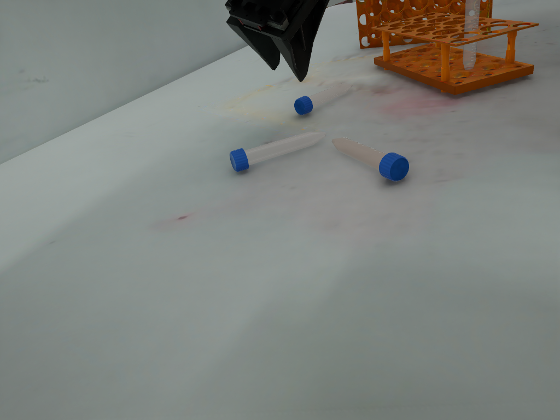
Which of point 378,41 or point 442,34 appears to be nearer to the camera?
point 442,34

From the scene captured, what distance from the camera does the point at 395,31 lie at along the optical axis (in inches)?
22.22

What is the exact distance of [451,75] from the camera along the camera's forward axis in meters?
0.50

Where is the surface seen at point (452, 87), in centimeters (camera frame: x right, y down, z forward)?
(19.4, -13.8, 47.1)

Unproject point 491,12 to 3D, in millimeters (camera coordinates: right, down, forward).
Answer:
(352, -328, 698)

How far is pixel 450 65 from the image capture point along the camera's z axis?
53.7cm

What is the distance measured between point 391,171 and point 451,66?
28.5cm

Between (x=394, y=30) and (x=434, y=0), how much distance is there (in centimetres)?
22.5

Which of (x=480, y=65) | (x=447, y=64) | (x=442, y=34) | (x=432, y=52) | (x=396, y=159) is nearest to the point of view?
(x=396, y=159)

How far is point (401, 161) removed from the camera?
33.1 centimetres

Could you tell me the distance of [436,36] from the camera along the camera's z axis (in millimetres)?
496

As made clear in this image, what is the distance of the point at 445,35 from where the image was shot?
49.2 cm

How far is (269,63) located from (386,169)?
0.23m

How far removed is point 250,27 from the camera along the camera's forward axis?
418 millimetres

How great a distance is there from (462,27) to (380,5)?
0.496ft

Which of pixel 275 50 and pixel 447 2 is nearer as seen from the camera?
pixel 275 50

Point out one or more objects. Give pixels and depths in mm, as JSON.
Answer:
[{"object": "orange rack", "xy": [478, 78], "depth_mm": 475}]

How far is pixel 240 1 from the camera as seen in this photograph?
0.41 m
